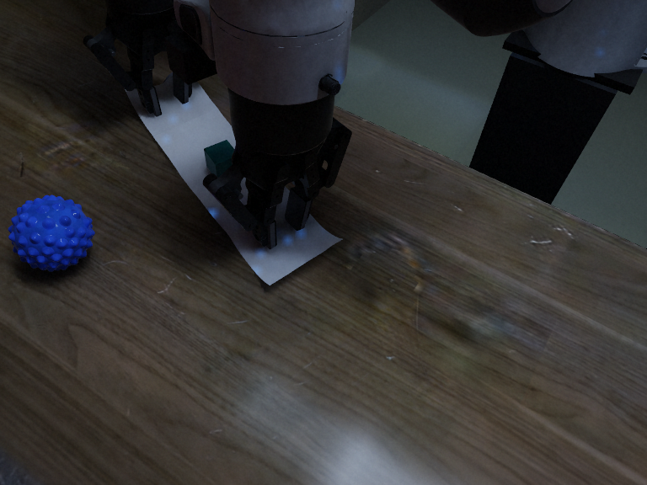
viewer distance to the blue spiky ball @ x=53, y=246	0.412 metres
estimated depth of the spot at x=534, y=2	0.255 metres
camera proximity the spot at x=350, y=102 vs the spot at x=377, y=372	The spot at x=377, y=372
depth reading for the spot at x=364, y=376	0.405 metres
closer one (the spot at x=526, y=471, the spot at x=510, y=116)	The spot at x=526, y=471
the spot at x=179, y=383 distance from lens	0.396 metres
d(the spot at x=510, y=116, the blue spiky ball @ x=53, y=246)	0.619 metres
